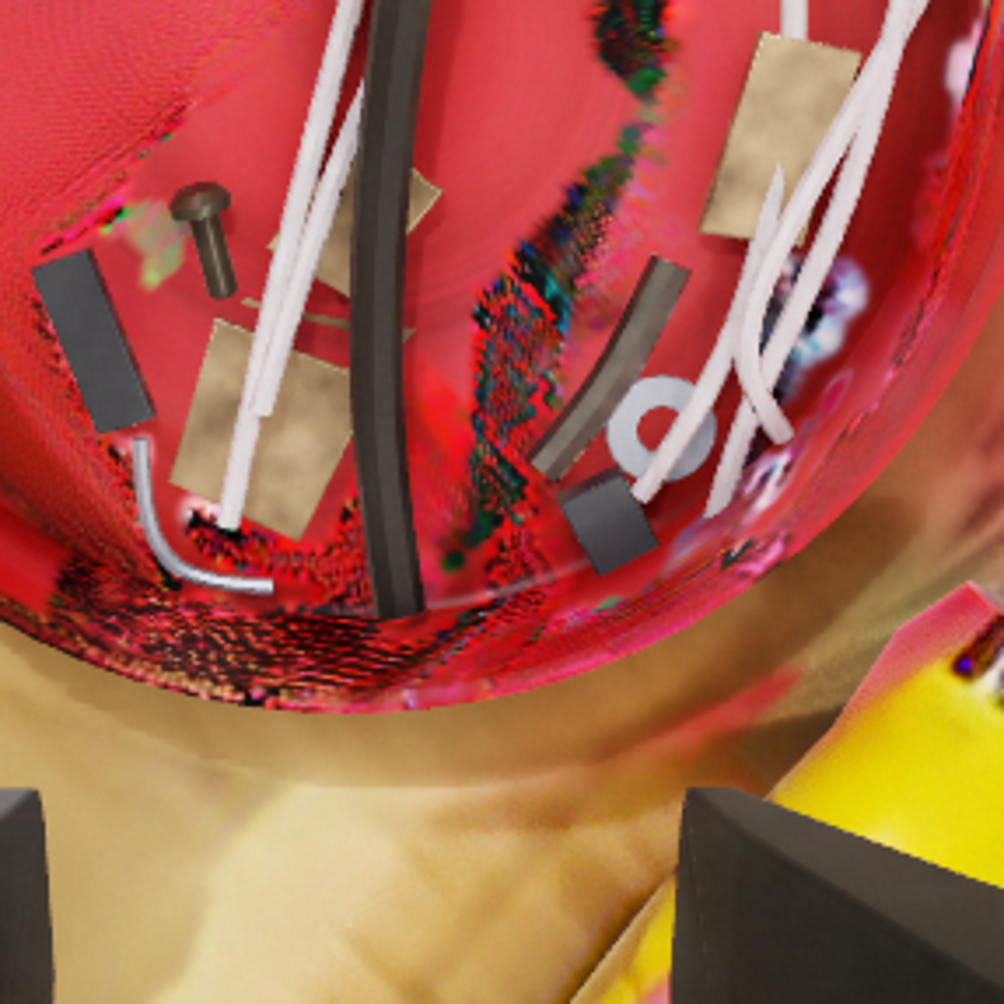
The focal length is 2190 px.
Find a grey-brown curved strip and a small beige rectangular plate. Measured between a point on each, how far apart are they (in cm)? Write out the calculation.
Grey-brown curved strip: at (655, 313), depth ≈ 19.2 cm
Small beige rectangular plate: at (792, 92), depth ≈ 18.5 cm
Difference in the image plane ≈ 2.1 cm
Depth difference = 19.2 − 18.5 = 0.7 cm
Total distance = √(difference in the image plane² + depth difference²) = √(2.1² + 0.7²) = 2.2 cm
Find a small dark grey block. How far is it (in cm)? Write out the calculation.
Position in the image: (103, 390)
Edges: (59, 256), (127, 426)
Span in the image = √((127 − 59)² + (426 − 256)²) = 183 px
Real span ≈ 1.6 cm
Distance from the camera = focal length × real span ÷ span in the image = 2190 × 1.6 ÷ 183 = 19.1 cm
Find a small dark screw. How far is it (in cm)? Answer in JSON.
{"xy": [208, 201], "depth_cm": 18.9}
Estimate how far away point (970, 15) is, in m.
0.185
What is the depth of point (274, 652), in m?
0.196
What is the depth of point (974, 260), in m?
0.178
